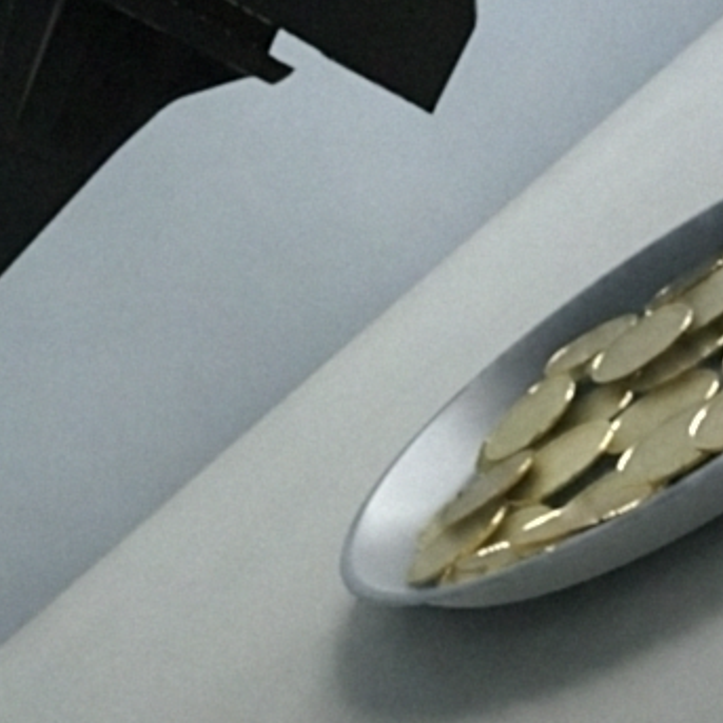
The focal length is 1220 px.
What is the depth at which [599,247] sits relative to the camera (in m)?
0.552

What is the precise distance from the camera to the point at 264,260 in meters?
0.806

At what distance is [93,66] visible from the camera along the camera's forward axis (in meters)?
0.241

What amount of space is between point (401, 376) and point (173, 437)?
215mm

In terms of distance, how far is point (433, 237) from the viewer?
0.861 meters

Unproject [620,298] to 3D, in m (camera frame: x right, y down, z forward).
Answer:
(0.086, -0.020, 0.405)

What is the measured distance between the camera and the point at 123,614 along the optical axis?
55.2cm

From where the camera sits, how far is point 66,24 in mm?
233

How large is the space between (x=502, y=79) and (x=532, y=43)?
4.0 centimetres

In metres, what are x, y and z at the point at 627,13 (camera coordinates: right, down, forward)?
(0.204, -0.262, 0.961)

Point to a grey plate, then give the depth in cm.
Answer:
[369, 555], 32.9 cm

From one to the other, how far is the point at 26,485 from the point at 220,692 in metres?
0.393

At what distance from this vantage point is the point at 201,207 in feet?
2.606

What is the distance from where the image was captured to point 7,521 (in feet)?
2.344
